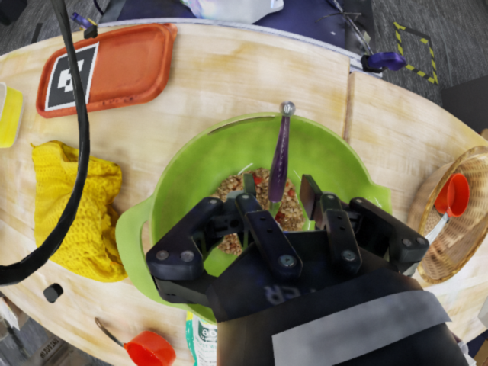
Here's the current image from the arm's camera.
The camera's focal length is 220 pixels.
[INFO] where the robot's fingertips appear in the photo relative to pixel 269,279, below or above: above
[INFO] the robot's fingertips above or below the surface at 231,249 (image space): above
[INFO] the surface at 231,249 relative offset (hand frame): 4 centimeters left, 9 centimeters down and 2 centimeters forward
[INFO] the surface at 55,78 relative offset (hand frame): 32 centimeters left, 13 centimeters up and 11 centimeters forward
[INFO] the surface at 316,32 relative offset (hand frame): 11 centimeters right, 19 centimeters up and 24 centimeters forward
